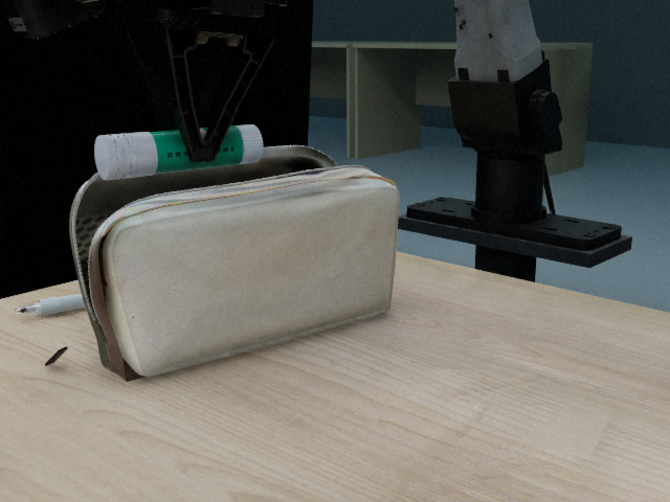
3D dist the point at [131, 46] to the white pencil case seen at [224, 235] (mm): 120
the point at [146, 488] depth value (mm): 354
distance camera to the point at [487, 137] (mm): 730
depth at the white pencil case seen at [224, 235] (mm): 463
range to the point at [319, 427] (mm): 408
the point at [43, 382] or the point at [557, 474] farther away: point at [43, 382]
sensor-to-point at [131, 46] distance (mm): 464
